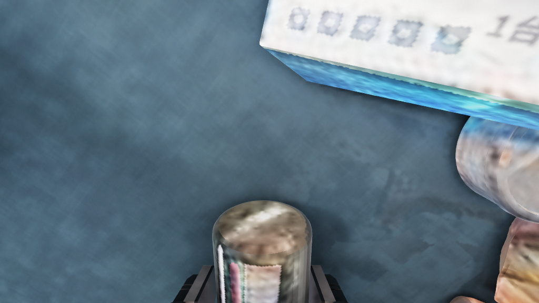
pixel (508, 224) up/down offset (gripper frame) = 0.03 m up.
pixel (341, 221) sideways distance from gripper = 0.05 m to the right.
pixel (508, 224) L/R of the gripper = Right.
